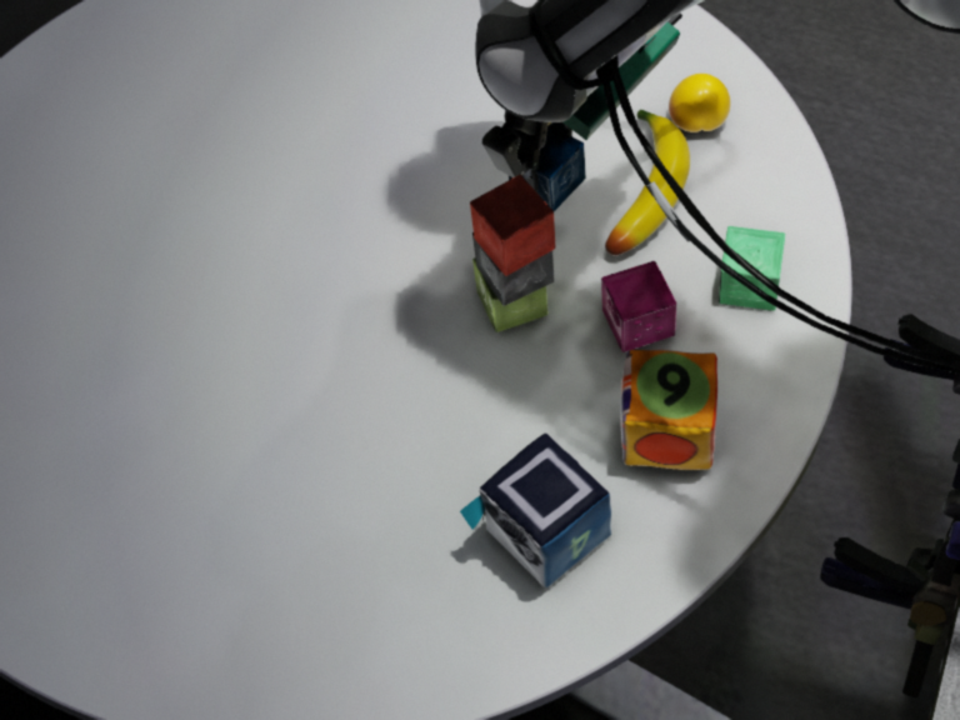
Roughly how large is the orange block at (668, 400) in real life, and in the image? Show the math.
Real span ≈ 10.3 cm
Edges: (665, 467), (671, 350)
Span in pixels = √((671 − 665)² + (467 − 350)²) = 117 px
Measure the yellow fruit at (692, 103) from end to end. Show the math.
Real span ≈ 6.2 cm
Edges: (669, 103), (731, 103)
Span in pixels = 731 − 669 = 62 px
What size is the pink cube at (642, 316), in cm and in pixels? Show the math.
Real span ≈ 7.4 cm
Edges: (626, 269), (651, 343)
Span in pixels = √((651 − 626)² + (343 − 269)²) = 78 px
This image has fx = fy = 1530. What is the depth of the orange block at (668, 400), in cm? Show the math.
Distance = focal length × real span / span in pixels = 1530 × 10.3 / 117 = 134.7 cm
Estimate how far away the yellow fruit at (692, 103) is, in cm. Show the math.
Distance = focal length × real span / span in pixels = 1530 × 6.2 / 62 = 153.0 cm
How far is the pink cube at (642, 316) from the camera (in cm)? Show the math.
Distance = focal length × real span / span in pixels = 1530 × 7.4 / 78 = 145.2 cm
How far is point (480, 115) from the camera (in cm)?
159.8
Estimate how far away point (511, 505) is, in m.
1.248
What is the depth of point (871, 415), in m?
2.198
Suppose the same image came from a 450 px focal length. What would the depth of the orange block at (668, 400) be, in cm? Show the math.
Distance = focal length × real span / span in pixels = 450 × 10.3 / 117 = 39.6 cm
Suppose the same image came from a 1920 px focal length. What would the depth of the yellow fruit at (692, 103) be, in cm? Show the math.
Distance = focal length × real span / span in pixels = 1920 × 6.2 / 62 = 192.0 cm
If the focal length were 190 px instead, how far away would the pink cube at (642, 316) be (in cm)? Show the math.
Distance = focal length × real span / span in pixels = 190 × 7.4 / 78 = 18.0 cm
